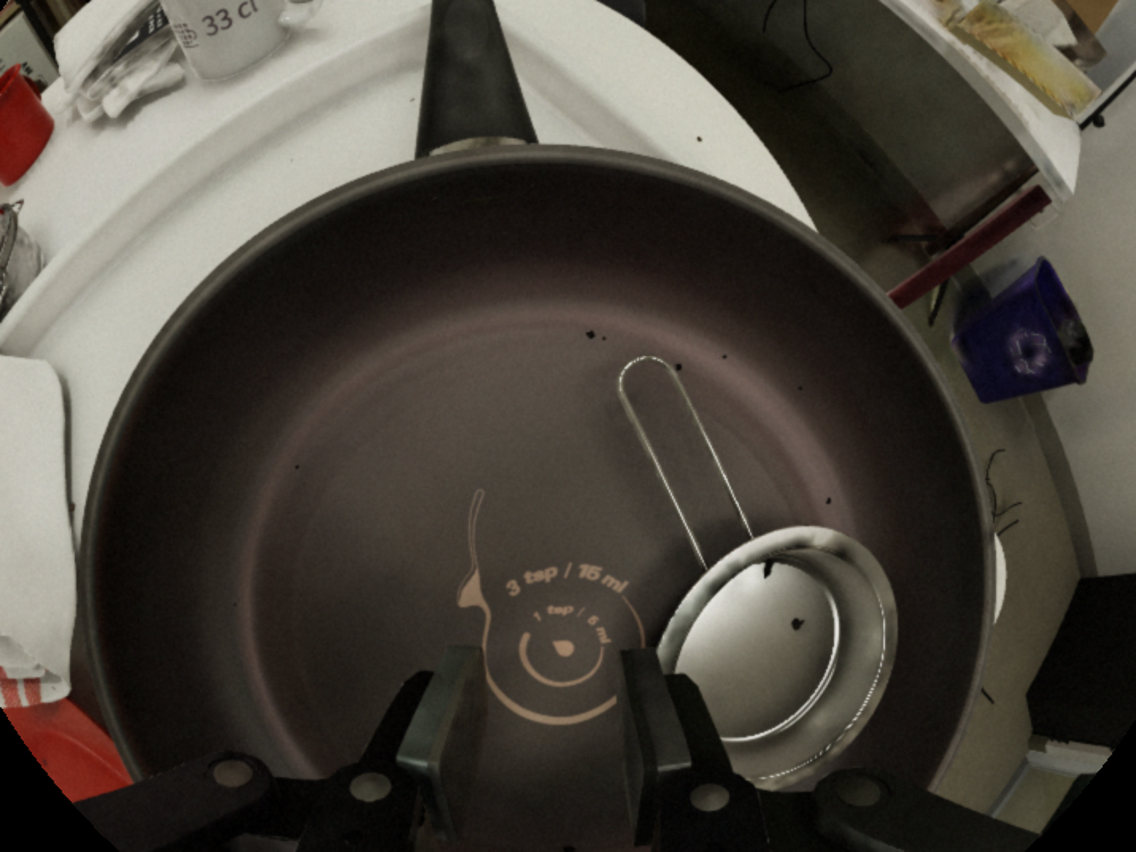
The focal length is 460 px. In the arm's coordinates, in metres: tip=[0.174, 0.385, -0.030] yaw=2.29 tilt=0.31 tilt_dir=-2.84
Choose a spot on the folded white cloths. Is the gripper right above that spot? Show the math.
Folded white cloths: pixel (139, 78)
Going straight down, the gripper lands at: (536, 618)
Gap right in the picture ≈ -0.306 m
Gap up in the picture ≈ 0.289 m
Picture right, in the arm's axes = (cos(yaw), sin(yaw)) = (cos(2.29), sin(2.29)) = (-0.659, 0.752)
Picture up, in the arm's axes = (-sin(yaw), cos(yaw)) = (-0.752, -0.659)
Move = gap right × picture right + gap up × picture up = -0.306 × (-0.659, 0.752) + 0.289 × (-0.752, -0.659) = (-0.016, -0.421) m
Goal = tip + move = (0.174, 0.385) + (-0.016, -0.421) = (0.158, -0.036) m
Length of the move = √((-0.016)² + (-0.421)²) = 0.421 m
Lined up (within 0.02 m)? 0.421 ≥ 0.02, so no
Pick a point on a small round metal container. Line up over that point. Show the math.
Small round metal container: pixel (744, 647)
Going straight down, the gripper lands at: (536, 618)
Gap right in the picture ≈ 0.077 m
Gap up in the picture ≈ -0.018 m
Picture right, in the arm's axes = (cos(yaw), sin(yaw)) = (cos(2.29), sin(2.29)) = (-0.659, 0.752)
Picture up, in the arm's axes = (-sin(yaw), cos(yaw)) = (-0.752, -0.659)
Move = gap right × picture right + gap up × picture up = 0.077 × (-0.659, 0.752) + (-0.018) × (-0.752, -0.659) = (-0.037, 0.070) m
Goal = tip + move = (0.174, 0.385) + (-0.037, 0.070) = (0.137, 0.455) m
Length of the move = √((-0.037)² + 0.070²) = 0.079 m
Lined up already (within 0.02 m)? 0.079 ≥ 0.02, so no
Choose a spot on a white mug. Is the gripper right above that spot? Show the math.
White mug: pixel (218, 21)
Going straight down, the gripper lands at: (536, 618)
Gap right in the picture ≈ -0.213 m
Gap up in the picture ≈ 0.291 m
Picture right, in the arm's axes = (cos(yaw), sin(yaw)) = (cos(2.29), sin(2.29)) = (-0.659, 0.752)
Picture up, in the arm's axes = (-sin(yaw), cos(yaw)) = (-0.752, -0.659)
Move = gap right × picture right + gap up × picture up = -0.213 × (-0.659, 0.752) + 0.291 × (-0.752, -0.659) = (-0.078, -0.352) m
Goal = tip + move = (0.174, 0.385) + (-0.078, -0.352) = (0.096, 0.033) m
Length of the move = √((-0.078)² + (-0.352)²) = 0.361 m
Lined up (within 0.02 m)? 0.361 ≥ 0.02, so no
